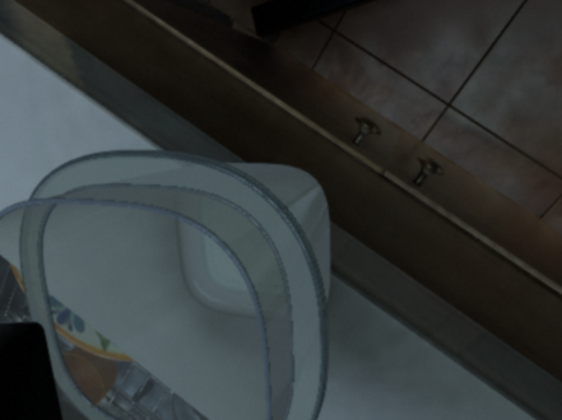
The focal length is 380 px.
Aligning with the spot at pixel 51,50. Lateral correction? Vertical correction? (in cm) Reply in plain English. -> 10.4 cm to the left and 5.8 cm up, then it's aligned.
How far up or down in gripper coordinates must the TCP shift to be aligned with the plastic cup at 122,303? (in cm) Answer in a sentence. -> In gripper coordinates, the vertical correction needed to align with the plastic cup at 122,303 is 1.7 cm down.
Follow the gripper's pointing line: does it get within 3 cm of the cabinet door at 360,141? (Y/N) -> N
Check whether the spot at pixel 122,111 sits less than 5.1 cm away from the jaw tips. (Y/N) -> N
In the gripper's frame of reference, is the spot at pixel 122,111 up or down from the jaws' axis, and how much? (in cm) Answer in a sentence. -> The up/down move of the end effector in its own frame that lines it up with the spot at pixel 122,111 is 3.5 cm up.
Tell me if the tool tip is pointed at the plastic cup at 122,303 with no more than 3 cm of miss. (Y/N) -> N
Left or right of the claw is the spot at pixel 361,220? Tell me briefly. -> Right, judging by the image.
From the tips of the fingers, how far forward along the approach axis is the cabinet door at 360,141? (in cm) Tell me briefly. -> 33.8 cm along the approach axis.
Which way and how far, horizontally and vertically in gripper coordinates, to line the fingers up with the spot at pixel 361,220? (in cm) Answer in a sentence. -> To line the gripper up with the spot at pixel 361,220 in its own frame, it should move 3.0 cm to the right and 3.4 cm down.
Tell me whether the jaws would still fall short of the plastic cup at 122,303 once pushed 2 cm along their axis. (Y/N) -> Y
